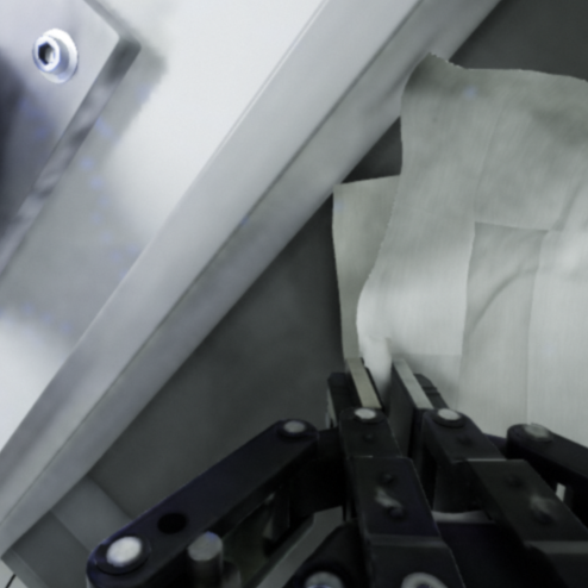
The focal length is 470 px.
the depth at the surface at column 257, row 10, in centimeters? Roughly is fine. -> That's 19 centimetres.
Straight-line distance, the surface at column 289, row 317 to the surface at column 257, row 10, in centimeters? Roughly is fine. -> Around 15 centimetres.
For this image, determine the depth of the surface at column 289, row 317. Use centimeters. Roughly is fine. -> 27 centimetres.
What's the distance from my viewpoint to the surface at column 217, row 371, in centimeters? Roughly is fine. -> Looks like 29 centimetres.
Would the surface at column 427, row 182 be more than 30 centimetres from the camera in this shot? (Y/N) -> N
From where the camera sits, does the surface at column 538, row 561 lie nearer than the surface at column 252, row 155? (Y/N) -> Y
What is the distance between the surface at column 538, row 561 and the surface at column 217, row 371, measured point to point, in centimeters? Roughly is fine. -> Looks like 24 centimetres.
